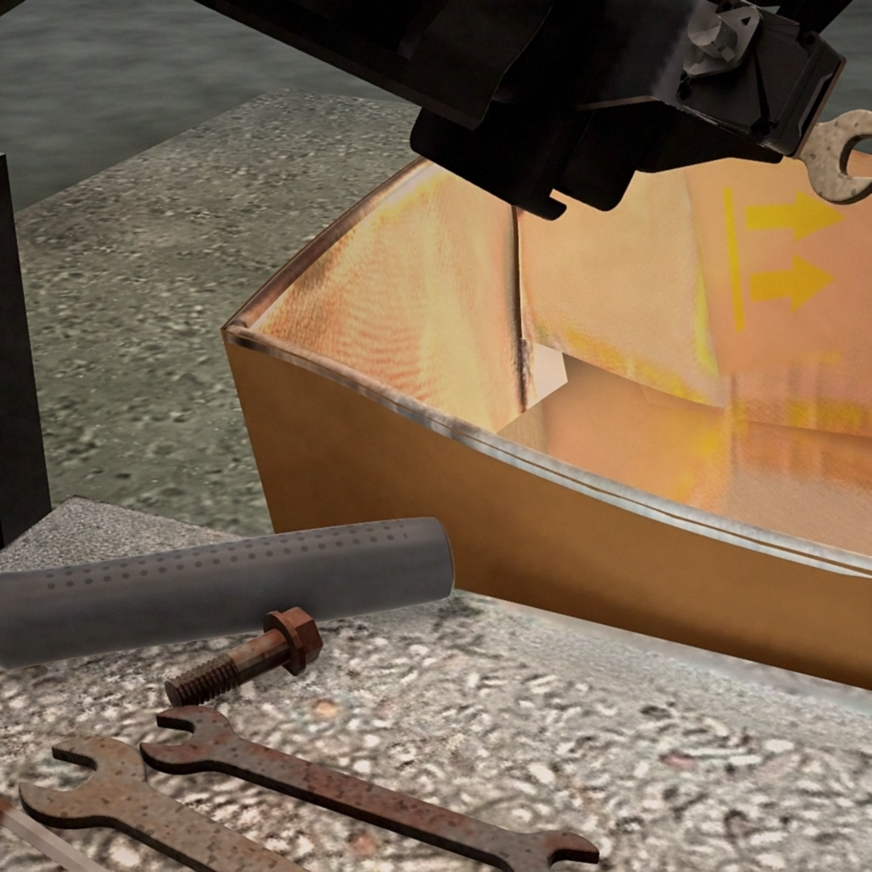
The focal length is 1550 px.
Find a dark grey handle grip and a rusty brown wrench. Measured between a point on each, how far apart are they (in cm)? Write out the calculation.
Dark grey handle grip: pixel (33, 605), depth: about 41.7 cm
Rusty brown wrench: pixel (215, 730), depth: about 39.9 cm
Gap in the image plane: about 6.0 cm
Depth gap = 41.7 - 39.9 = 1.8 cm
Straight-line distance = sqrt(gap in the image plane^2 + depth gap^2) = sqrt(6.0^2 + 1.8^2) = 6.3 cm
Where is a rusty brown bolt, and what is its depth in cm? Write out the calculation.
Position in the image: (197, 685)
Edges: (176, 676), (319, 633)
Size in pixels = sqrt((319 - 176)^2 + (676 - 633)^2) = 149 px
Real size: about 4.0 cm
Distance = focal length * real size / size in pixels = 1550 * 4.0 / 149 = 41.6 cm
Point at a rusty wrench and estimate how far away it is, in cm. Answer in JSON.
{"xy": [121, 787], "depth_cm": 37.9}
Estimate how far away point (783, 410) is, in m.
0.78
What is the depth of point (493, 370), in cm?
71.8
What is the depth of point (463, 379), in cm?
69.7
